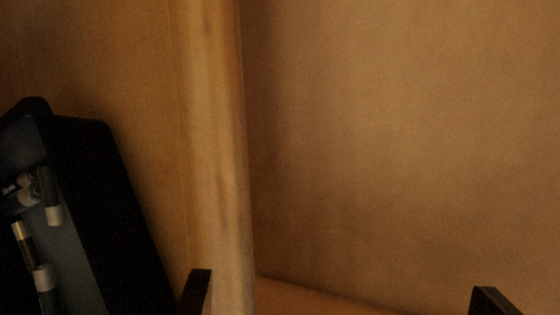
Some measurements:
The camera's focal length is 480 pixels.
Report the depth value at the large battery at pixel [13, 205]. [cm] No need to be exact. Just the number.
34
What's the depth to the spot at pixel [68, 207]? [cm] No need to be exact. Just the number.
24
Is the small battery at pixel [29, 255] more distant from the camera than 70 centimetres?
No
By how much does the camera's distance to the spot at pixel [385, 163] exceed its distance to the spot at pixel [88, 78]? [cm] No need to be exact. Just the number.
8
